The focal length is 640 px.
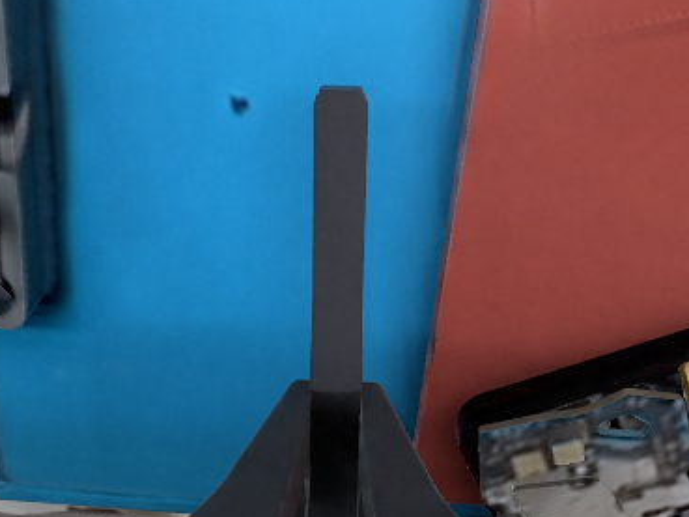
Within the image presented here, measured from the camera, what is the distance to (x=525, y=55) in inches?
4.13

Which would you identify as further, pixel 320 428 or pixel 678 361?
pixel 678 361

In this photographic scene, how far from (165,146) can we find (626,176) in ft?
0.287

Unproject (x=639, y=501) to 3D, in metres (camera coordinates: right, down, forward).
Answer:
(0.065, 0.053, 0.147)

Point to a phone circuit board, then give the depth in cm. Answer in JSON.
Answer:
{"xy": [553, 497], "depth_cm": 14.5}

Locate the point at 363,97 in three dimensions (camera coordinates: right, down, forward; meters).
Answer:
(0.002, -0.020, 0.079)

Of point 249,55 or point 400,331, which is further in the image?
point 400,331

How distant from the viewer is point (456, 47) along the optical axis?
11.2 cm

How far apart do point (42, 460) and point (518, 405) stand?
0.117 m

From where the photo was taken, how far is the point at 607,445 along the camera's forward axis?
14.0 centimetres

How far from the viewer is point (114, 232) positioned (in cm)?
13.3

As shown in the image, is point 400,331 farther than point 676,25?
Yes

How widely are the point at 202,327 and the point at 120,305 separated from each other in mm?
18

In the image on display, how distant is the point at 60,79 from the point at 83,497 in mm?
110

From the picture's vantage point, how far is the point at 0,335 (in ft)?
0.483

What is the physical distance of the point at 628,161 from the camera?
0.116m

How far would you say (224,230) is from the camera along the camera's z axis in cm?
13.3

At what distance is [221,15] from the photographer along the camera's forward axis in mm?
109
